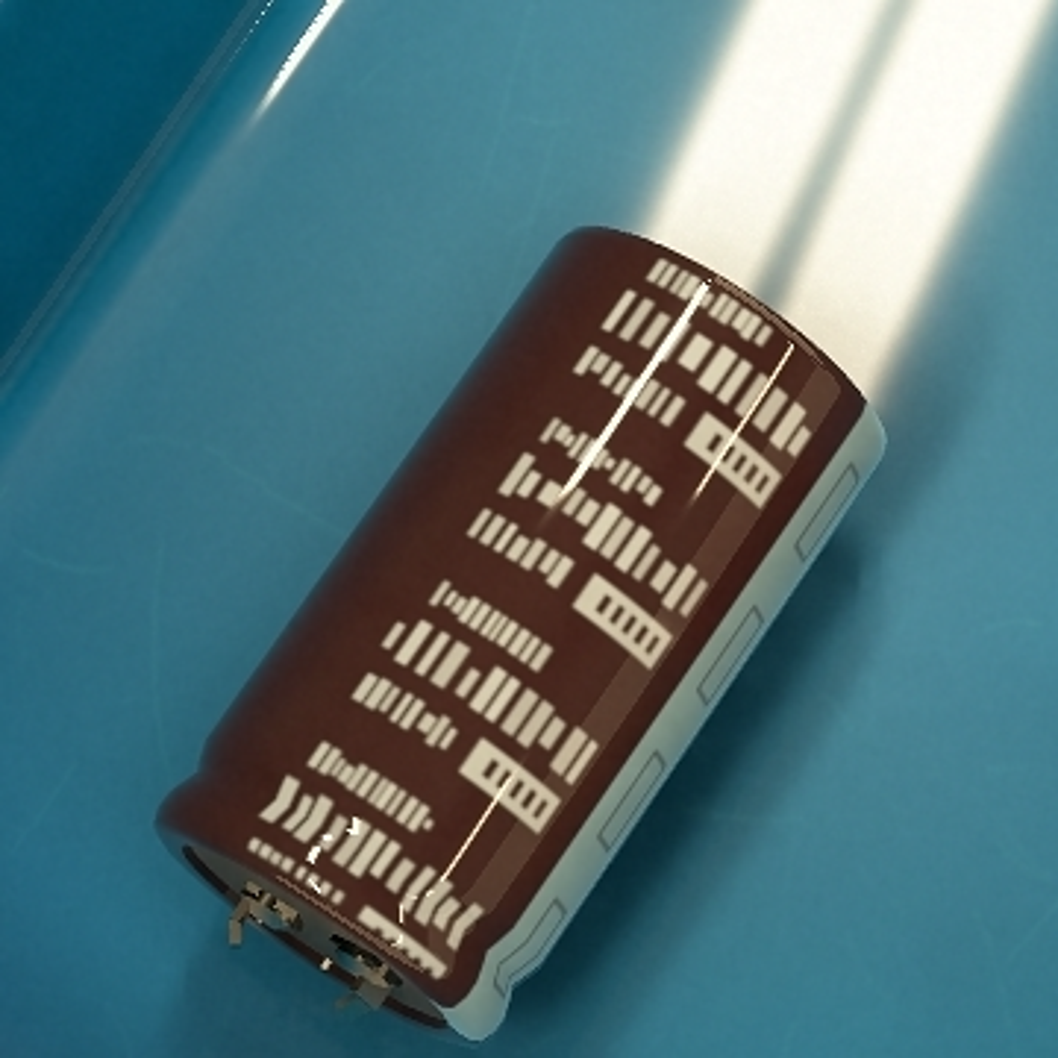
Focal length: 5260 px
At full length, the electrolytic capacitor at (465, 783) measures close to seven centimetres.
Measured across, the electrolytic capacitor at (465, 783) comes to three centimetres.
